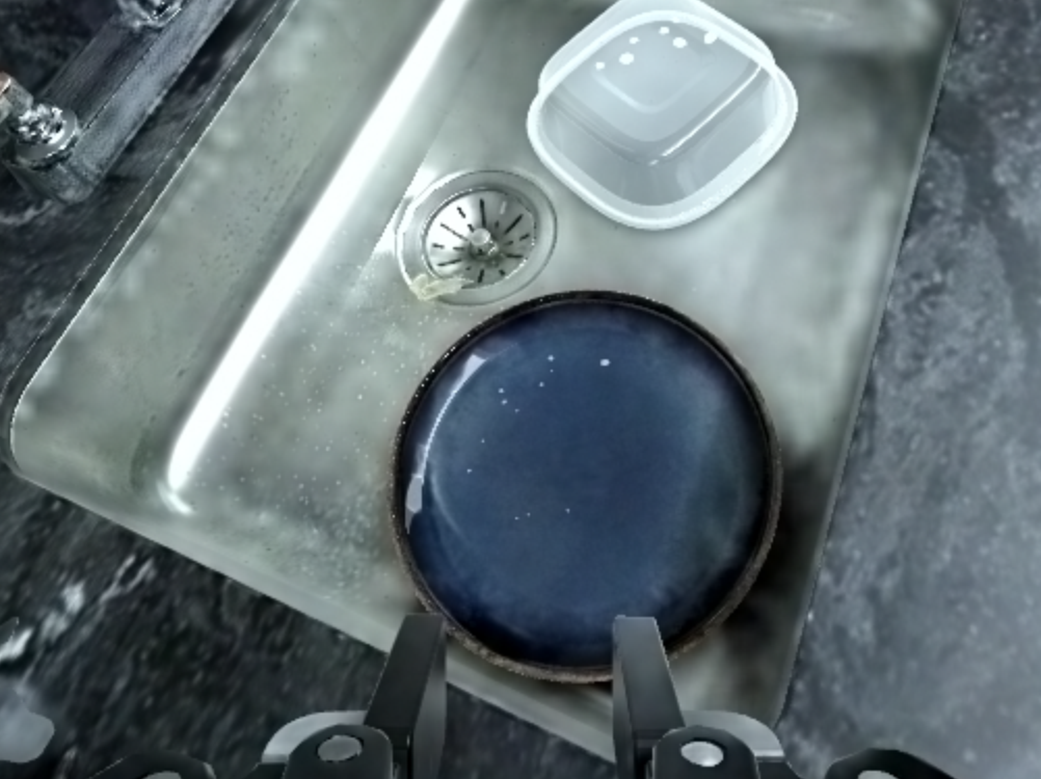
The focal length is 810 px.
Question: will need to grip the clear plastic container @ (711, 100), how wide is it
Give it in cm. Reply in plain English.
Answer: I'd estimate 16.1 cm.

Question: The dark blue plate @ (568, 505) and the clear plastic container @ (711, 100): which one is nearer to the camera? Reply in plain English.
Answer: Should be the dark blue plate.

